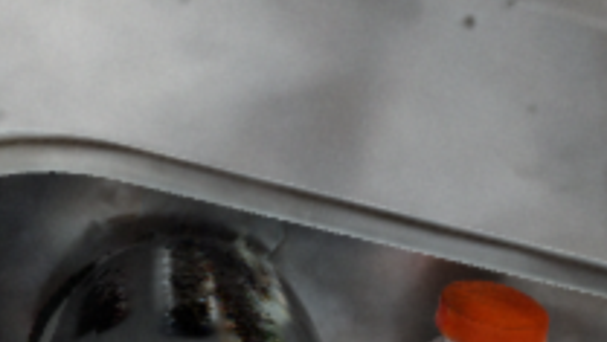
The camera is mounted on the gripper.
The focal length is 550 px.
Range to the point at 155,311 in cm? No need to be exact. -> 20
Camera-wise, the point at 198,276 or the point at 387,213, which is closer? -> point at 387,213
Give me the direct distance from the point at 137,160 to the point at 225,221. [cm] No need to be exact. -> 15
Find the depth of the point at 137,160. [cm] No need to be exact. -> 13
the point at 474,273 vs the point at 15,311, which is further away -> point at 474,273
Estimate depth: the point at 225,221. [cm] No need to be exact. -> 27
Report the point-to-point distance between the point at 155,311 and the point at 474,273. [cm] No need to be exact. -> 18
